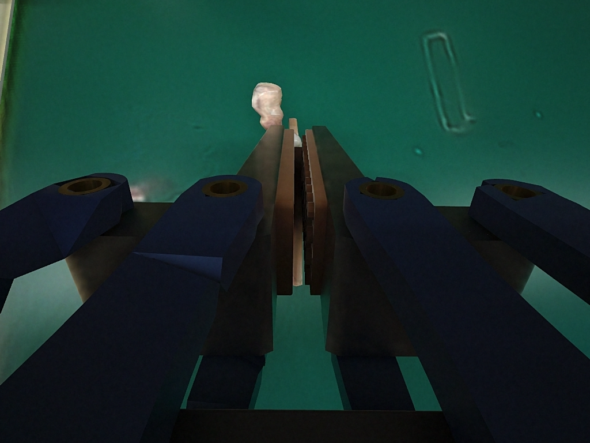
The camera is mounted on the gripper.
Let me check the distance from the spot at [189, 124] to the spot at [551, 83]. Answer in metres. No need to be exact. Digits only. 0.17
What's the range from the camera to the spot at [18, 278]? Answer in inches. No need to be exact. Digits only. 5
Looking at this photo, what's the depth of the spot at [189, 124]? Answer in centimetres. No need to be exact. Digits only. 14
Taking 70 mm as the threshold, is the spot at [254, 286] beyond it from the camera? no
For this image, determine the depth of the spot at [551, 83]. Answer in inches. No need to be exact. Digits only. 6
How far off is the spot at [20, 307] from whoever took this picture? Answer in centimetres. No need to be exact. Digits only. 12
